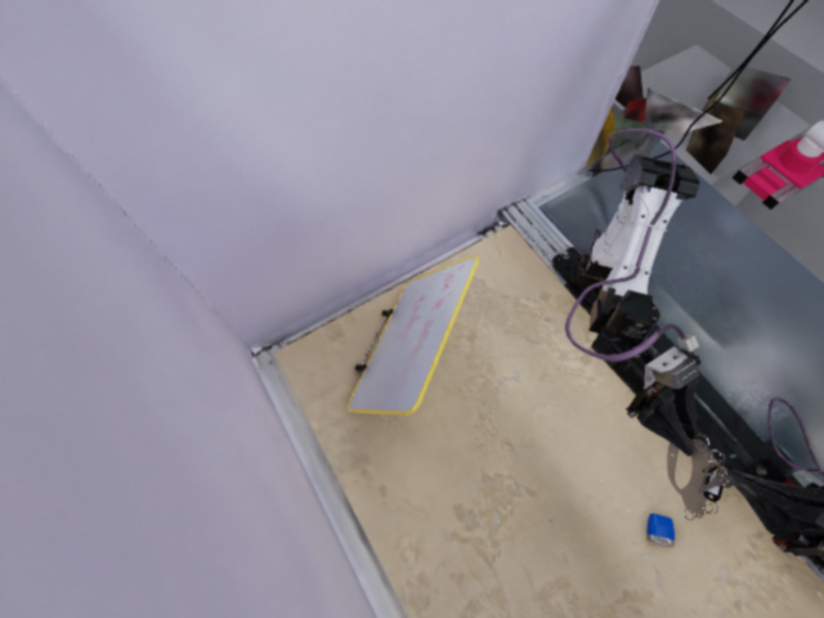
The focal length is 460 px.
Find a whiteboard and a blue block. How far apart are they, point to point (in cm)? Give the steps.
Whiteboard: at (388, 367), depth ≈ 95.9 cm
Blue block: at (661, 532), depth ≈ 89.6 cm
Gap across the image ≈ 61.4 cm
Depth gap = 95.9 - 89.6 = 6.3 cm
Straight-line distance = √(gap across the image² + depth gap²) = √(61.4² + 6.3²) = 61.7 cm
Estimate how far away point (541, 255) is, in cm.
120.2
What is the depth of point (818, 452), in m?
0.971
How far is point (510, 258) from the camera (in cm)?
120.5
